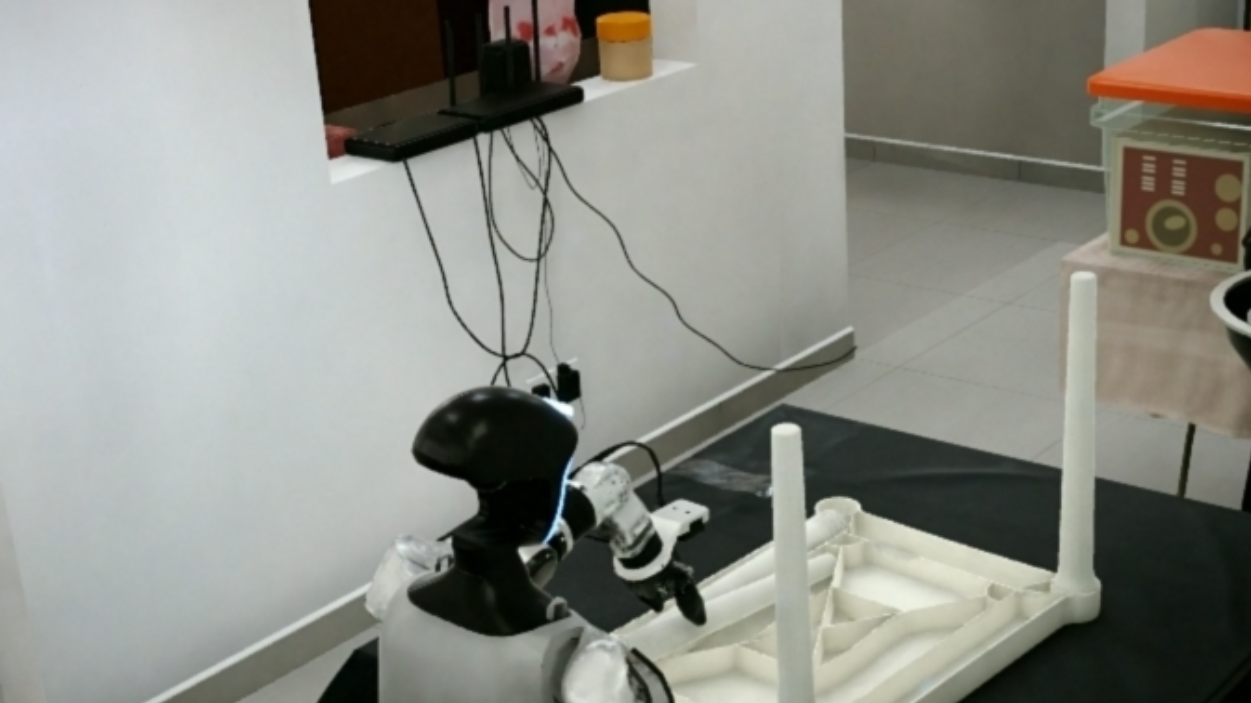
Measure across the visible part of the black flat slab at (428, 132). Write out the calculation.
Actual size ≈ 27.2 cm
Edge pixels: (348, 154), (475, 121)
Size in the image = √((475 − 348)² + (154 − 121)²) = 131 px
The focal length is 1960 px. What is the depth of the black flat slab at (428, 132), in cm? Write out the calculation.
Distance = focal length × actual size / size in the image = 1960 × 27.2 / 131 = 407.0 cm
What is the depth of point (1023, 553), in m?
2.539
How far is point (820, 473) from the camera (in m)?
2.795
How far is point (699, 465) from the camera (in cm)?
283.0
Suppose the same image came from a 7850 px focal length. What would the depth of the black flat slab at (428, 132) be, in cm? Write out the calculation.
Distance = focal length × actual size / size in the image = 7850 × 27.2 / 131 = 1629.9 cm
